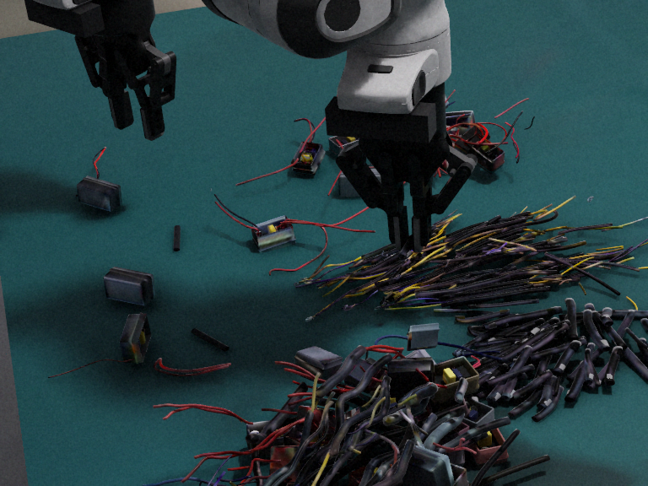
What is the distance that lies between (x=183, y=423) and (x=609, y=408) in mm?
368

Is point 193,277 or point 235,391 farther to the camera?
point 193,277

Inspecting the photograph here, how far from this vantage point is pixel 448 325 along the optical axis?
147.5 centimetres

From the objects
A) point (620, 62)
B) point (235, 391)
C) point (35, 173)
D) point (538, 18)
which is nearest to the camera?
point (235, 391)

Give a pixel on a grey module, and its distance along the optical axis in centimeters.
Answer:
(143, 294), 152.3 centimeters

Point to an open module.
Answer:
(314, 153)

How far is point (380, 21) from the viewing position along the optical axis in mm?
1274

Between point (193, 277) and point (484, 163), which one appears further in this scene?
point (484, 163)

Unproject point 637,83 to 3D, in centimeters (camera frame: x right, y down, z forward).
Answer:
(37.9, -19.3, 190.3)

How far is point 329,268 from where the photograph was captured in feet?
5.180

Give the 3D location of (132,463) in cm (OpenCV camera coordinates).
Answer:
(-16.1, 18.6, 132.7)

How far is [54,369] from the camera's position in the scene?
1.458m

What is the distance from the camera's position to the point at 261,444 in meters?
1.261

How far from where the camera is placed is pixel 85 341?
4.905 ft

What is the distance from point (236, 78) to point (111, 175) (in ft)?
0.919

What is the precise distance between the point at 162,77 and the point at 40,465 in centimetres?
44.3

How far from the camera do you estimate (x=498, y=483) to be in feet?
4.166

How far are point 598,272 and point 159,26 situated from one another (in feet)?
2.845

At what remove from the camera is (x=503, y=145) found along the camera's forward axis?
178.5 cm
